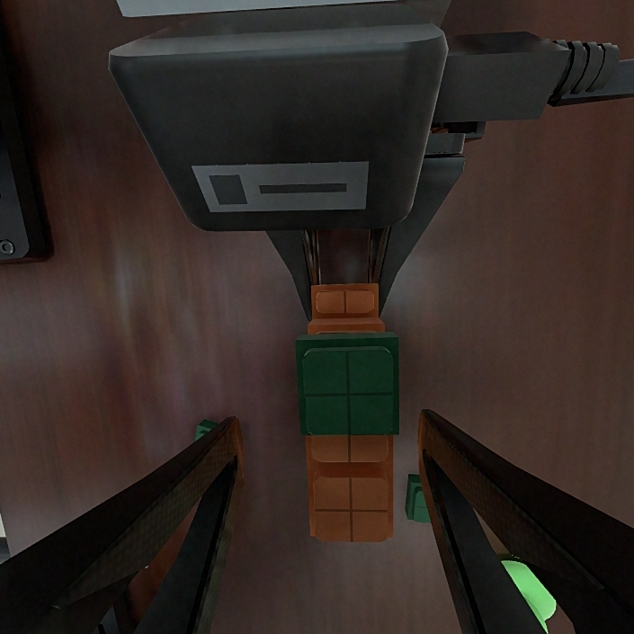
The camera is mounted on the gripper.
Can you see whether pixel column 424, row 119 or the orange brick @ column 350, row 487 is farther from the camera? The orange brick @ column 350, row 487
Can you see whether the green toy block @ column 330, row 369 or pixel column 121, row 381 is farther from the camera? Pixel column 121, row 381
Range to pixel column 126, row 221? 20 centimetres
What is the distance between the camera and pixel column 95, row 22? 19 centimetres
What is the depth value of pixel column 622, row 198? 17 centimetres
